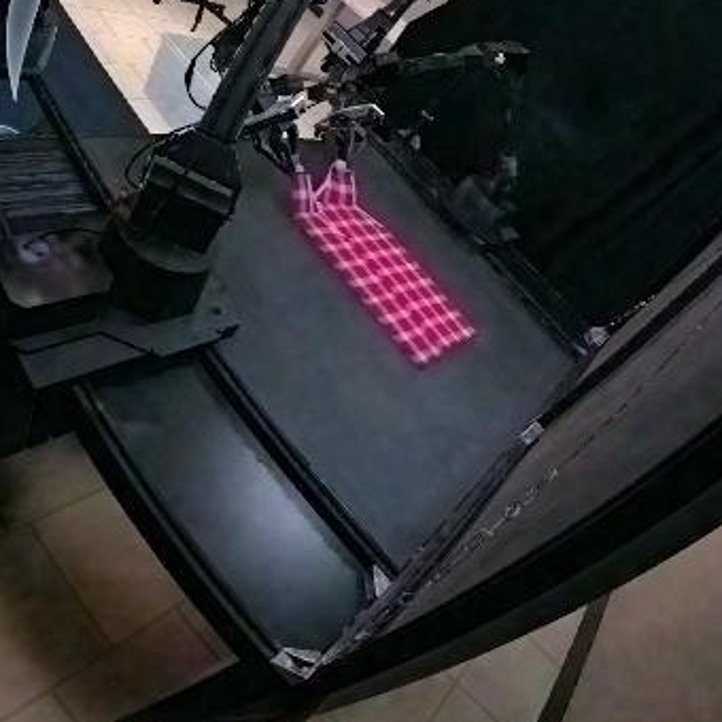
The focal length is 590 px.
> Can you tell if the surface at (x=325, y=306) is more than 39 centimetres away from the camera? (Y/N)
Y.
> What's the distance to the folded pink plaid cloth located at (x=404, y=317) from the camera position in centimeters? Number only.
94.9
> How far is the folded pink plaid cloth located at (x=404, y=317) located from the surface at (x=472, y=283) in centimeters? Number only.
32.3
